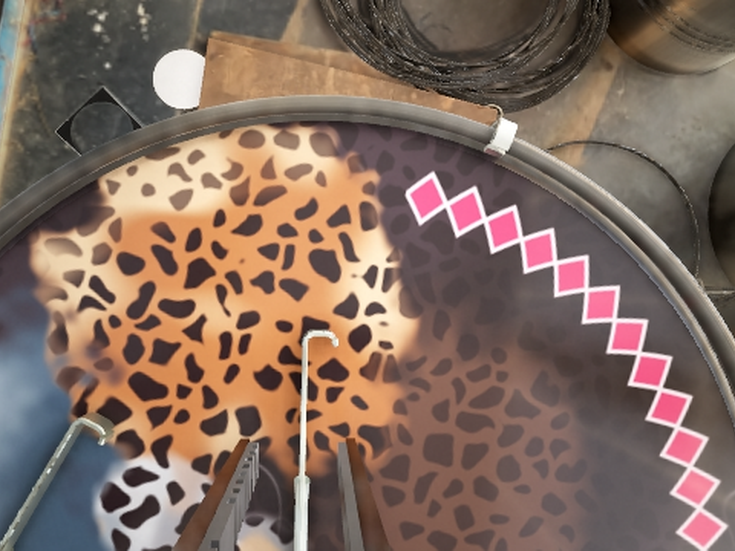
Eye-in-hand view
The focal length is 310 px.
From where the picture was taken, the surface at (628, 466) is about 16.1 cm away.
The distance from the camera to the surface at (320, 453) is 13.2 cm.
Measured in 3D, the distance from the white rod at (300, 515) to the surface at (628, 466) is 14.9 cm.
